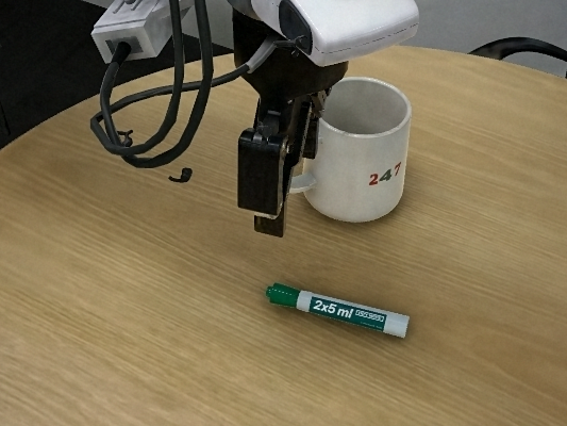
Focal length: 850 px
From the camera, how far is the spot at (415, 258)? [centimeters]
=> 77.4 cm
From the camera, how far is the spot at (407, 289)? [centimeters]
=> 74.9 cm
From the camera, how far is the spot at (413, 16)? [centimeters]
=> 46.0 cm
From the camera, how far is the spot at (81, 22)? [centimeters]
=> 229.0 cm
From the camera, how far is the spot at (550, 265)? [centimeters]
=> 77.3 cm
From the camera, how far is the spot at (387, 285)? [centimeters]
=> 75.0 cm
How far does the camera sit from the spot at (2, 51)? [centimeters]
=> 222.5 cm
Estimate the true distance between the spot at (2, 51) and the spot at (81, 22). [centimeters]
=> 22.3 cm
